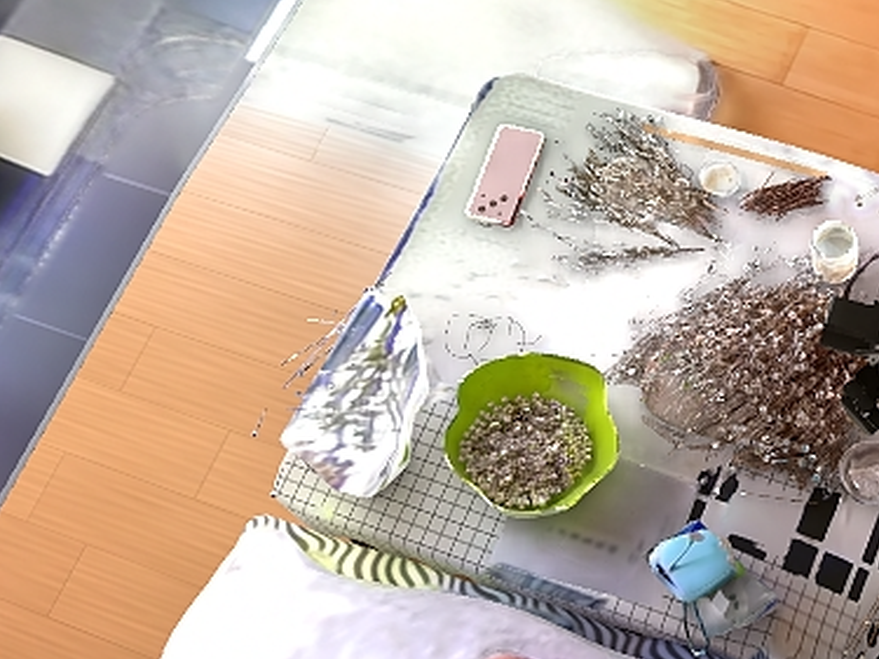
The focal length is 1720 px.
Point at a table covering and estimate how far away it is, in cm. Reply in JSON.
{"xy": [598, 329], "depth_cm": 239.5}
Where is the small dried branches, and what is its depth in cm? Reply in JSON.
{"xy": [612, 181], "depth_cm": 249.0}
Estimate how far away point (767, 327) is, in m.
2.30
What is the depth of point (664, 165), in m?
2.48
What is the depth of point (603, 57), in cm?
309.3
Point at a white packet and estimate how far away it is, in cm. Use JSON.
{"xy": [362, 456], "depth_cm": 225.3}
